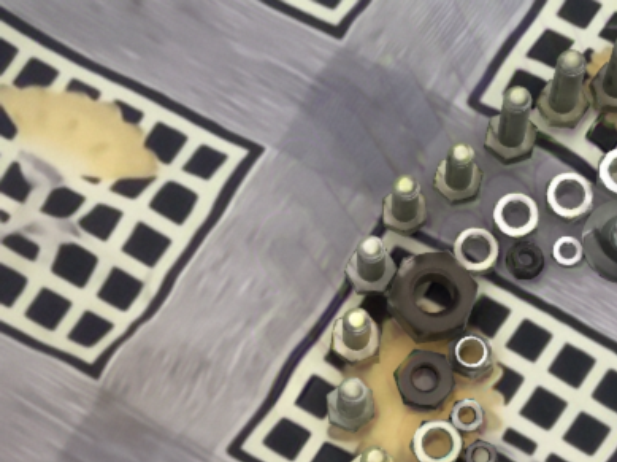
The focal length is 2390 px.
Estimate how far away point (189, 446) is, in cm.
93.8
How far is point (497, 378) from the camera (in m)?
0.948
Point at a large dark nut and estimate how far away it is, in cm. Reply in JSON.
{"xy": [452, 275], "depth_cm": 93.4}
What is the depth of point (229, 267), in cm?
95.7
